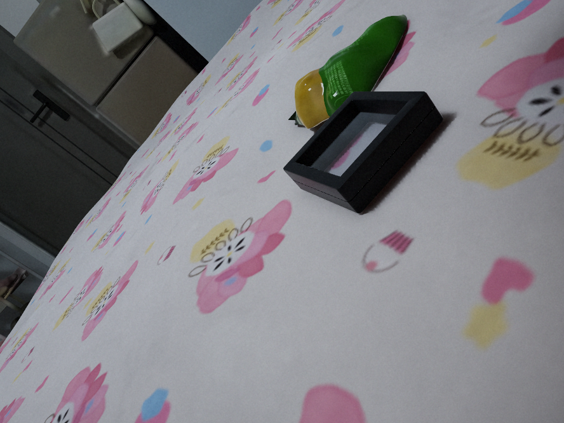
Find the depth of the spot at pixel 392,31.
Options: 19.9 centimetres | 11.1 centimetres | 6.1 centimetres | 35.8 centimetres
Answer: 35.8 centimetres
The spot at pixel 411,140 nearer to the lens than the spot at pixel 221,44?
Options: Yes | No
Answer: Yes
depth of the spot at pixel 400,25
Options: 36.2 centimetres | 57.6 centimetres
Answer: 36.2 centimetres
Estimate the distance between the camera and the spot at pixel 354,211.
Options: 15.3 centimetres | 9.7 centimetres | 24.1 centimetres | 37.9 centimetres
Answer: 24.1 centimetres
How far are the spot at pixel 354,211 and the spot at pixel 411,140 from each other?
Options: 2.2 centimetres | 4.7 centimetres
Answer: 4.7 centimetres
